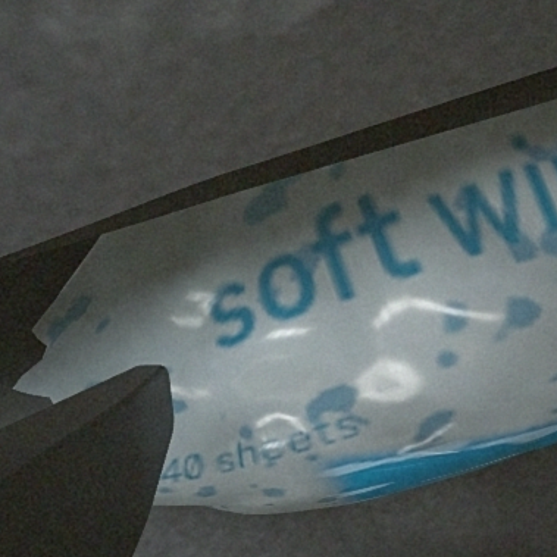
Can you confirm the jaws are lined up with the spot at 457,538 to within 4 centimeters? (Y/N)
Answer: N
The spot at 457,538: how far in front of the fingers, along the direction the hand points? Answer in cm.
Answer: About 4.8 centimeters.
